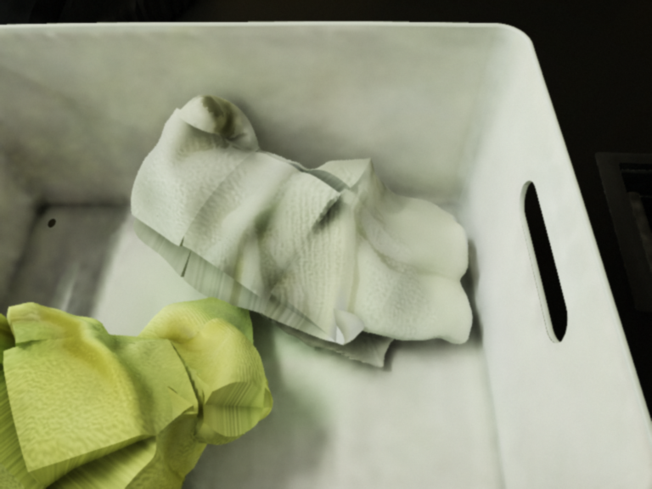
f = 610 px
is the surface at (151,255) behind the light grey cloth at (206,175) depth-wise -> yes
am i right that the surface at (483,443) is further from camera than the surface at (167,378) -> yes
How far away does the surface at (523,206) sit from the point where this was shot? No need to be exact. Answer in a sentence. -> In camera coordinates, the surface at (523,206) has a depth of 14 inches.
